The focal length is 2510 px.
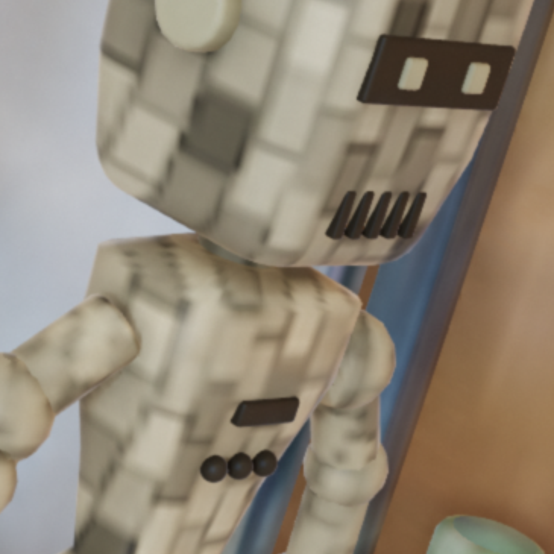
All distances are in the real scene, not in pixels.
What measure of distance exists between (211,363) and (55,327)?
2.8 cm

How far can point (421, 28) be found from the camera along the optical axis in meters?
0.418

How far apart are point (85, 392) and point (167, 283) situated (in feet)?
0.078

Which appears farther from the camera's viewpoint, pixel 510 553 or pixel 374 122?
pixel 510 553

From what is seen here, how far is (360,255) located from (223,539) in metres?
0.066

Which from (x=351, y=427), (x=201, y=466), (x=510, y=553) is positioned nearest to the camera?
(x=201, y=466)

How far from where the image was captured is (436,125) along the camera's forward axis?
0.434 m

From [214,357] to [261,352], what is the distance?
0.42 inches

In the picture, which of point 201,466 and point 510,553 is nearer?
point 201,466

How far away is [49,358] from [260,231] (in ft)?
0.140

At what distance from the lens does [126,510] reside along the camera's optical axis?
1.488 feet

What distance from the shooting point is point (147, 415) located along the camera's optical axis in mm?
442

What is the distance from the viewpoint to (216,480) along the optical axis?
45.1cm

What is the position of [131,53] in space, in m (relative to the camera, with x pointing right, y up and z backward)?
(-0.025, 0.039, -0.435)

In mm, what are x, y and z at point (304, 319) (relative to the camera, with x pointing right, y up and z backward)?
(5, -8, -449)

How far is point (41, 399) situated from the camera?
1.403 feet

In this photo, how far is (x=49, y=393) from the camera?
42.9 centimetres

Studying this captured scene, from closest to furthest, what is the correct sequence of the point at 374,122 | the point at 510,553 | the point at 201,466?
the point at 374,122, the point at 201,466, the point at 510,553

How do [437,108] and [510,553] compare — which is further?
[510,553]

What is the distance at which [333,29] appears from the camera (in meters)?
0.409

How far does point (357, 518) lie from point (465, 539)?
0.170 metres

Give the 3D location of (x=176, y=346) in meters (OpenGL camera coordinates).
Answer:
(-0.017, -0.012, -0.435)

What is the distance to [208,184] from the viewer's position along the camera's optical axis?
0.428 meters
